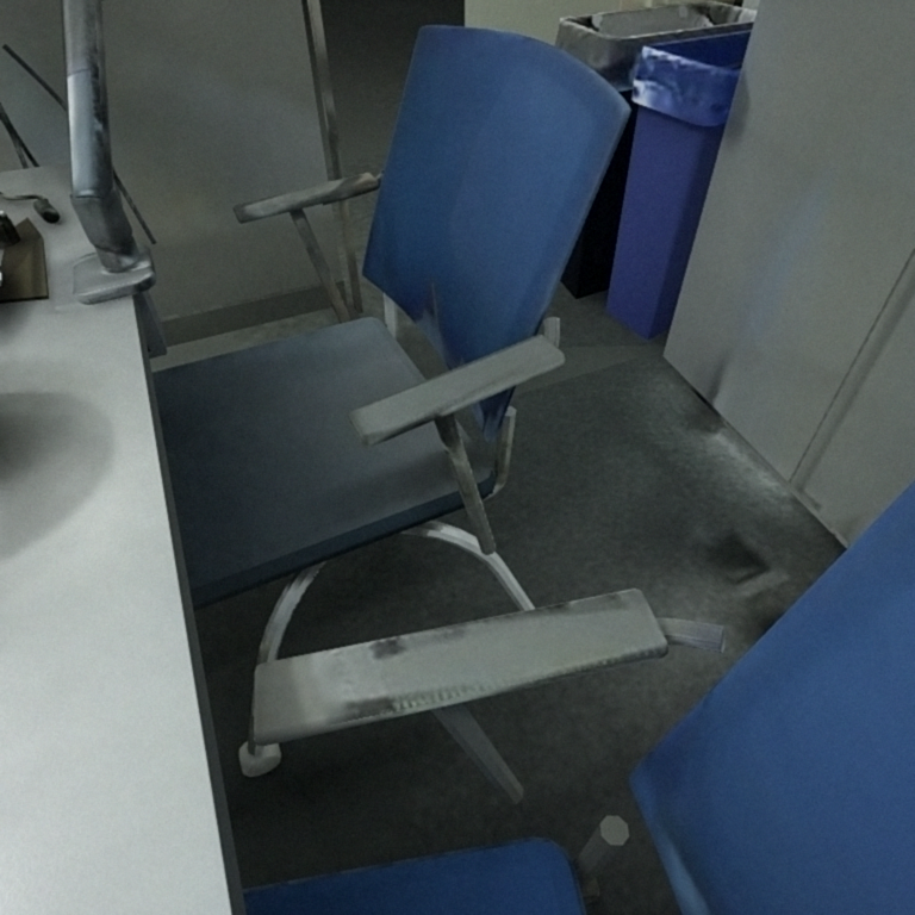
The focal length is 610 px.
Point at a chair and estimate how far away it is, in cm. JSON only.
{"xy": [500, 104], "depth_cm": 73.4}
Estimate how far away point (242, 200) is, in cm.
148.0
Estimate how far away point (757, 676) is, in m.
0.357
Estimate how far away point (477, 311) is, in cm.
78.3
